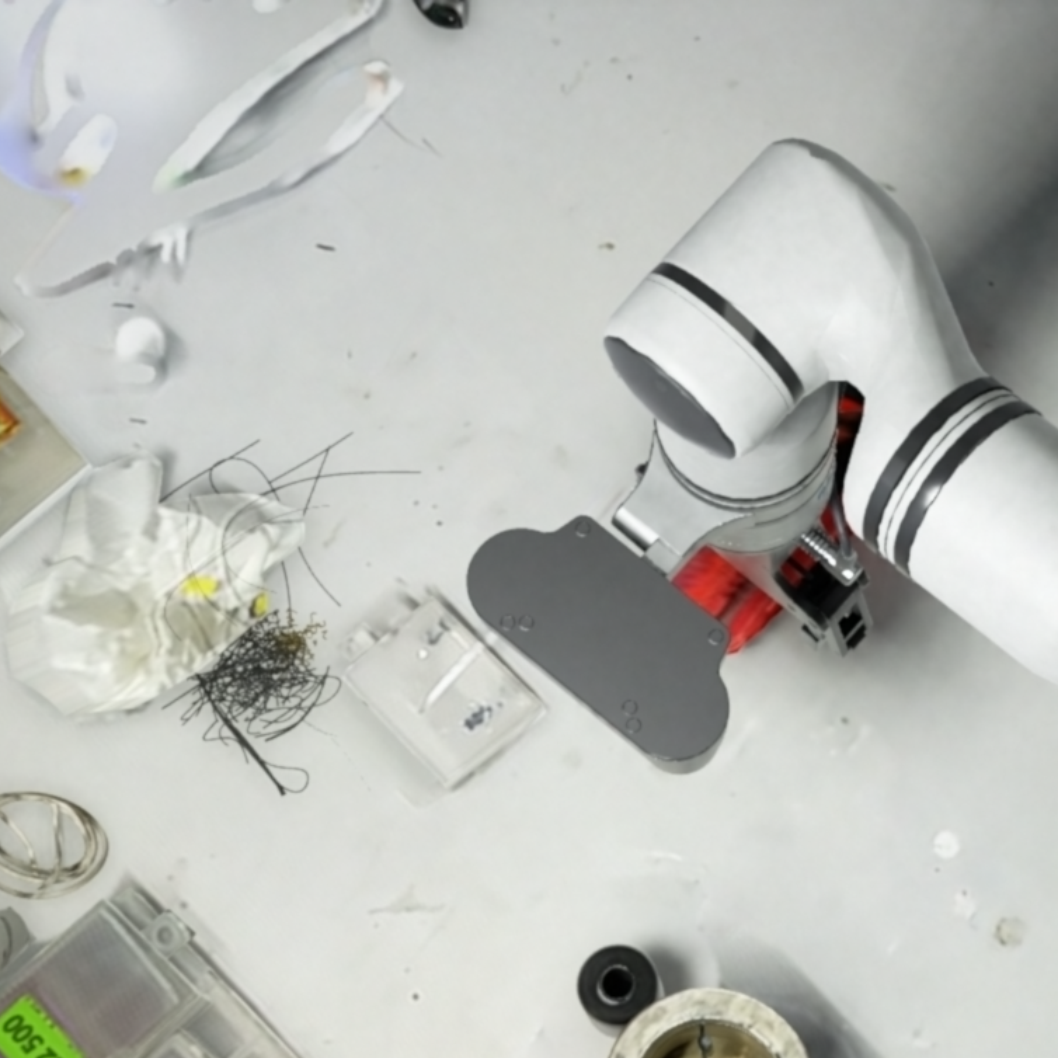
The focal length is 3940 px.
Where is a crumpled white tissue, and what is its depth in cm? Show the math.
Location: (75, 650)
Endpoints: (84, 712), (198, 496)
Size in the image = √((198 − 84)² + (712 − 496)²) = 244 px
Real size ≈ 9.1 cm
Depth = focal length × real size / size in the image = 3940 × 9.1 / 244 = 146.9 cm
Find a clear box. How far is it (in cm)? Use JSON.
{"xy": [17, 1033], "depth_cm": 140.8}
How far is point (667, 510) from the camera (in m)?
1.25
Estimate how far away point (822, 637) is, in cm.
143.3
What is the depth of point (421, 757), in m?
1.45
